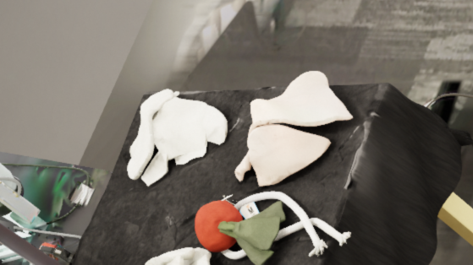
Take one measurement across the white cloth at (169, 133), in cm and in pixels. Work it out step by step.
True span ~ 14.0 cm
Edges: (149, 97), (185, 162)
Span in the image = sqrt((185 - 149)**2 + (162 - 97)**2) = 74 px
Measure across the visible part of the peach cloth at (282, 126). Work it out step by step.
True span ~ 13.2 cm
Edges: (267, 100), (306, 167)
Span in the image = sqrt((306 - 267)**2 + (167 - 100)**2) = 78 px
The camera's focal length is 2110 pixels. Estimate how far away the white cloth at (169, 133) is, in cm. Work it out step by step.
Distance = focal length * true span / span in the image = 2110 * 14.0 / 74 = 399.2 cm
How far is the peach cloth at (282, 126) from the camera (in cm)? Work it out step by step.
Distance = focal length * true span / span in the image = 2110 * 13.2 / 78 = 357.1 cm
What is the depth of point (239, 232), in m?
3.58
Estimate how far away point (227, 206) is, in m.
3.64
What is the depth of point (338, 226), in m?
3.52
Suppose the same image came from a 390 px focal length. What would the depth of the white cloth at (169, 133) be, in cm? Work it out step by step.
Distance = focal length * true span / span in the image = 390 * 14.0 / 74 = 73.8 cm
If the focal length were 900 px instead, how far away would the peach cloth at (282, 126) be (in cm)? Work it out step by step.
Distance = focal length * true span / span in the image = 900 * 13.2 / 78 = 152.3 cm
